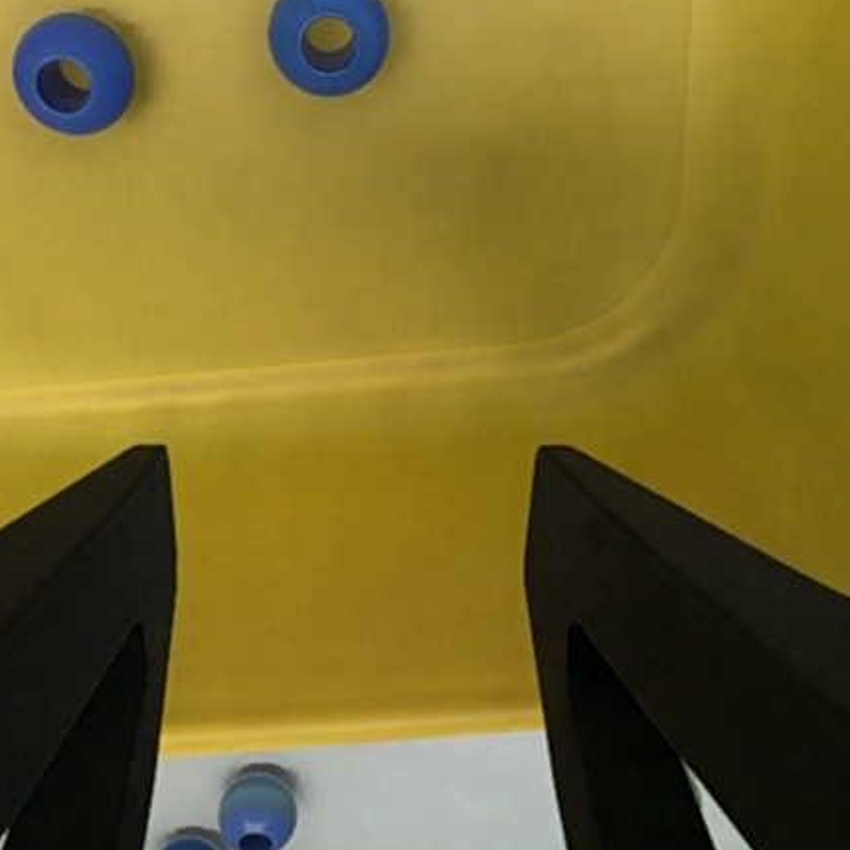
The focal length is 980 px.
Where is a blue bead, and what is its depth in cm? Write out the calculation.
Position in the image: (46, 78)
Opposite edges: (11, 74), (136, 74)
Apparent span = 136 - 11 = 125 px
Physical span ≈ 1.8 cm
Distance from the camera = focal length · physical span / apparent span = 980 · 1.8 / 125 = 14.1 cm
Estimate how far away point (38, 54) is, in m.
0.145
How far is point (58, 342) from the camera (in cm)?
18.3
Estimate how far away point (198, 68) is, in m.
0.161
